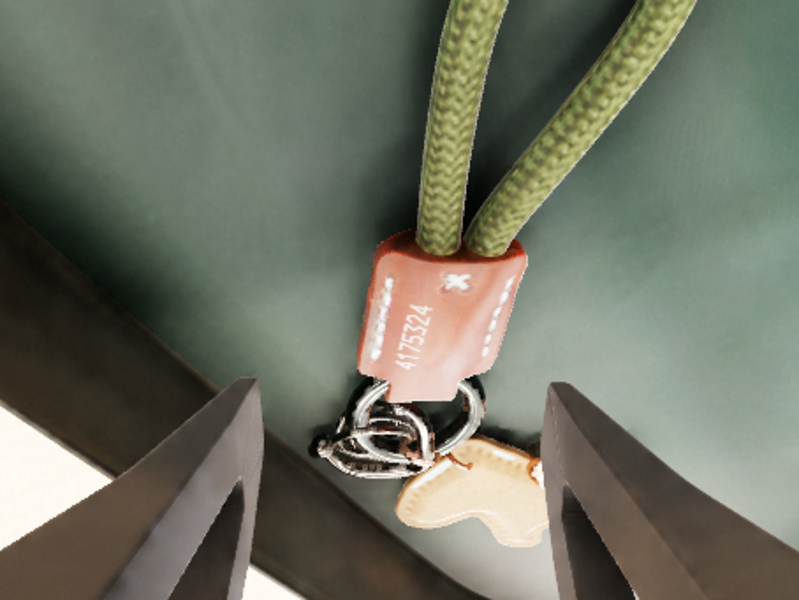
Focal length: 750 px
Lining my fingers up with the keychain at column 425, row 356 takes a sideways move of four millimetres to the right.
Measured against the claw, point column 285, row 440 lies left.
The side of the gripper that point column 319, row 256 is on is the left.
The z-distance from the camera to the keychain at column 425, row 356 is one hundred thirty-four millimetres.
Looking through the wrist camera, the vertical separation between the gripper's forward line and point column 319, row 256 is thirteen millimetres up.
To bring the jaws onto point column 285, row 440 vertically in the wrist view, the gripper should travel thirty-seven millimetres down.
